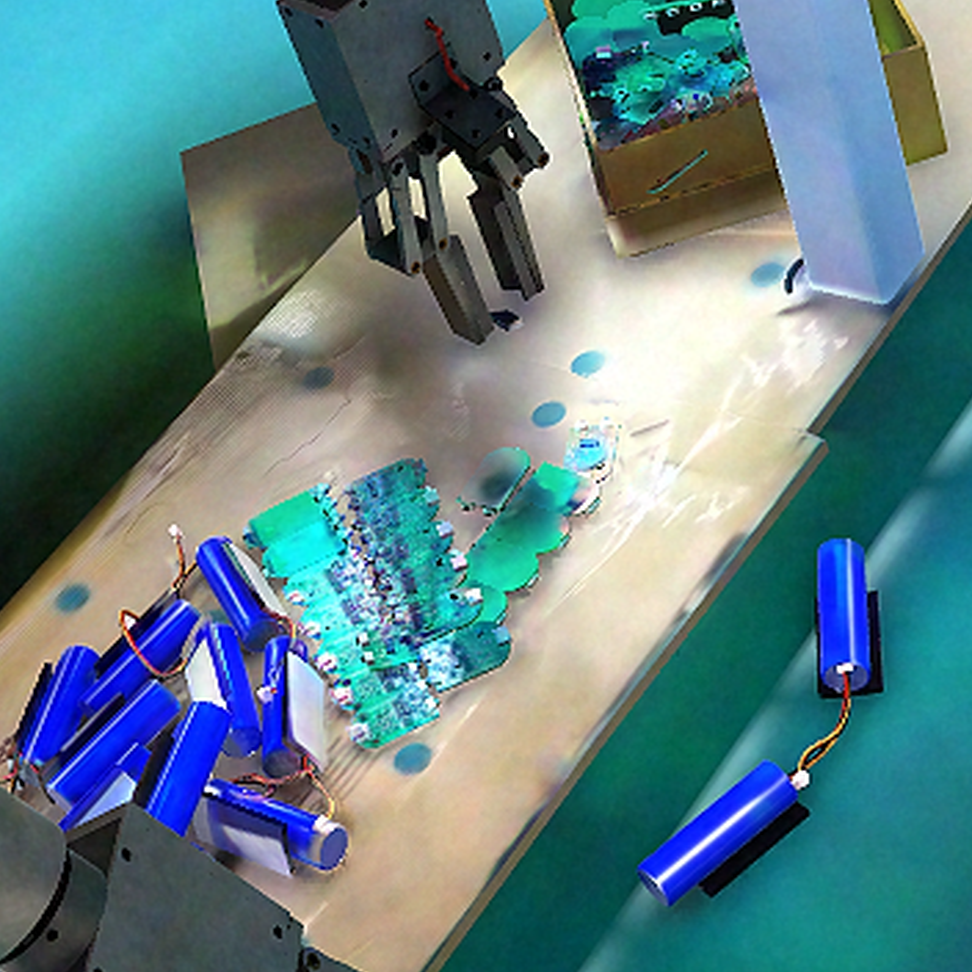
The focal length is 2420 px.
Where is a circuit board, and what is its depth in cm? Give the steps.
Location: (376, 503)
Opposite edges: (372, 569), (455, 534)
Size in pixels = sqrt((455 - 372)^2 + (569 - 534)^2) = 90 px
Real size: about 4.1 cm
Depth = focal length * real size / size in pixels = 2420 * 4.1 / 90 = 110.2 cm
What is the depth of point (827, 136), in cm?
107.7
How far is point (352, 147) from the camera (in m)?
1.121
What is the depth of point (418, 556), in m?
1.102
